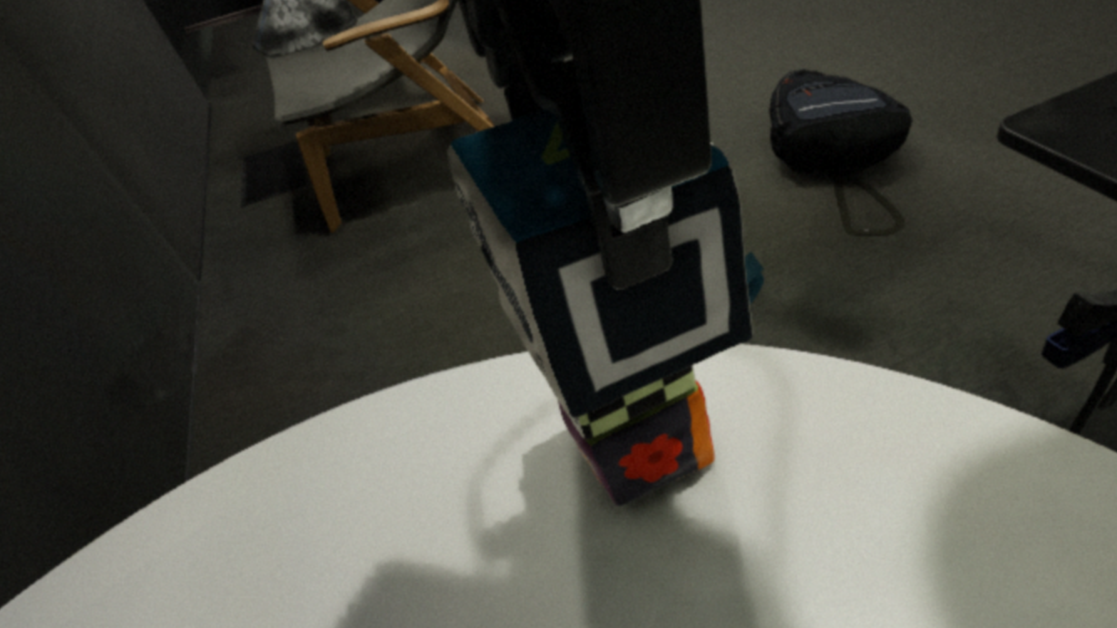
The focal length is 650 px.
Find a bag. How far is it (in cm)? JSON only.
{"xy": [809, 134], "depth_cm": 182.6}
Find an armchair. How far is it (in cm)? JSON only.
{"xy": [389, 39], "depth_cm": 184.8}
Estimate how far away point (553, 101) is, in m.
0.167
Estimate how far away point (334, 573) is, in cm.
43.0
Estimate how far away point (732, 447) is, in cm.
44.9
